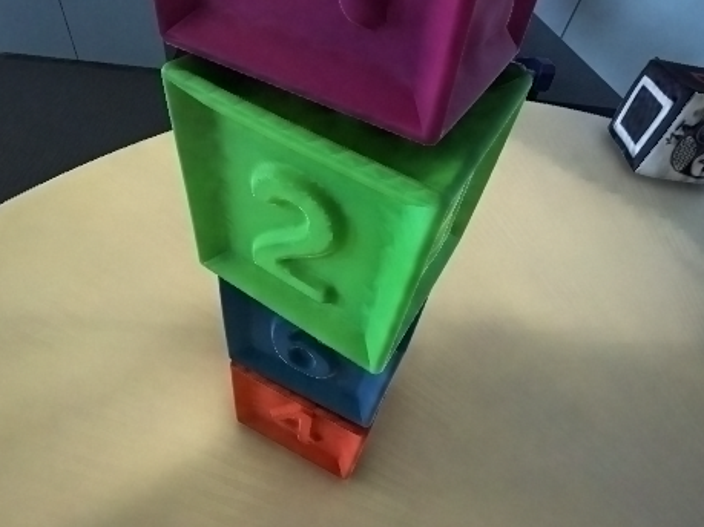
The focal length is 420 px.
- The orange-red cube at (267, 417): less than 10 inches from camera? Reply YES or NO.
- YES
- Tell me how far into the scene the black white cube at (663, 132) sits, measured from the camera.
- 13.8 inches
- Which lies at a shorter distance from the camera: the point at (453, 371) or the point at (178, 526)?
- the point at (178, 526)
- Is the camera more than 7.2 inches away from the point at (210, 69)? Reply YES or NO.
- NO
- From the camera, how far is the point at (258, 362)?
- 5.8 inches
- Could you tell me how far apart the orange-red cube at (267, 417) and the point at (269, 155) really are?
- 5.6 inches
